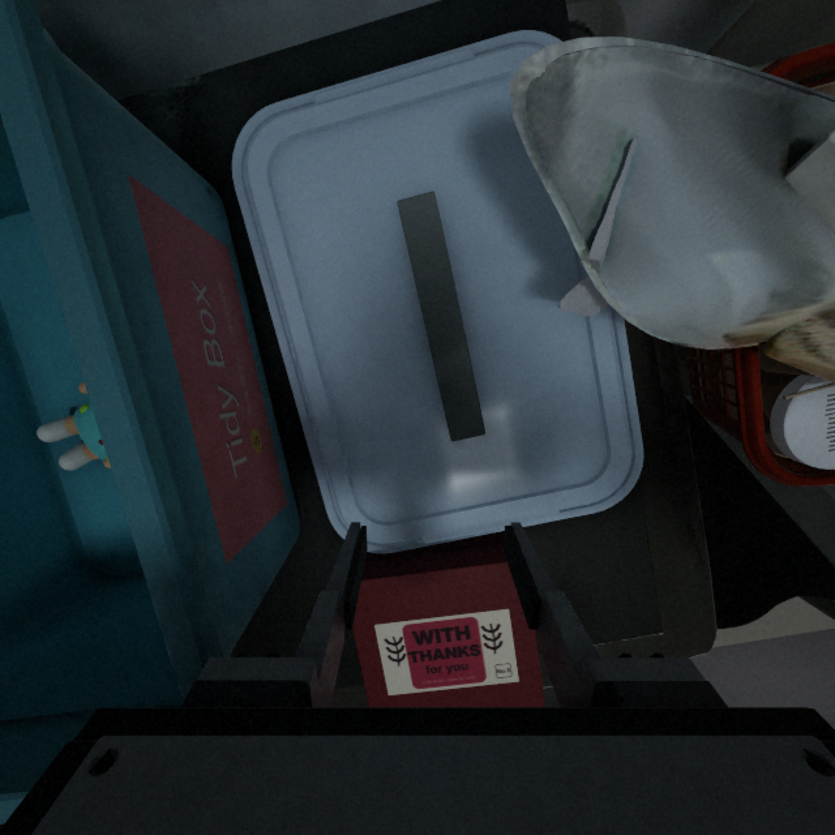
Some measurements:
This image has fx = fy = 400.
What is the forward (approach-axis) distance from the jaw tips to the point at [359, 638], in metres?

0.031 m

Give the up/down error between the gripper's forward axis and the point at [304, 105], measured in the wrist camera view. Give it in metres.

up: 0.197 m

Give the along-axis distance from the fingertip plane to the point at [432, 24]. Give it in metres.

0.121 m

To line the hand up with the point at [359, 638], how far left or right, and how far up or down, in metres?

left: 0.042 m, down: 0.093 m

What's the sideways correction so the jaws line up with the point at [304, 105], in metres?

left: 0.068 m

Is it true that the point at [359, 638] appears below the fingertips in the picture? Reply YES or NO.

YES

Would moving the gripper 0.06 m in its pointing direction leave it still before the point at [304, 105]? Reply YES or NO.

YES

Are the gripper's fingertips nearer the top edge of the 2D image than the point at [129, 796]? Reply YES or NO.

YES

